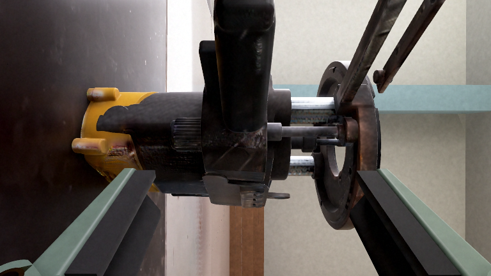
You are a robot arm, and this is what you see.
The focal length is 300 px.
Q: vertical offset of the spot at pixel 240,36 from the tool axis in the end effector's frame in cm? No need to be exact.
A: You need 6 cm up.
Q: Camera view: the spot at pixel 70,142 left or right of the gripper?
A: From what I can see, left.
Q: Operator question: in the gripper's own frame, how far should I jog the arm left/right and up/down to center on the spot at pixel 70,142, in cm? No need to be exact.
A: Move 14 cm left and 3 cm down.
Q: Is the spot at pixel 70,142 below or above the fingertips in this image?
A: In the image, the spot at pixel 70,142 is above the fingertips.
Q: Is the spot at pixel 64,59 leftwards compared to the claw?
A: Yep.
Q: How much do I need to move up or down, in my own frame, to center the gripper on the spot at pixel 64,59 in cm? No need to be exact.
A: Shift 3 cm up to line up.
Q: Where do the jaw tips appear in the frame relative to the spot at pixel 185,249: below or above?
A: The jaw tips appear above the spot at pixel 185,249 in the frame.
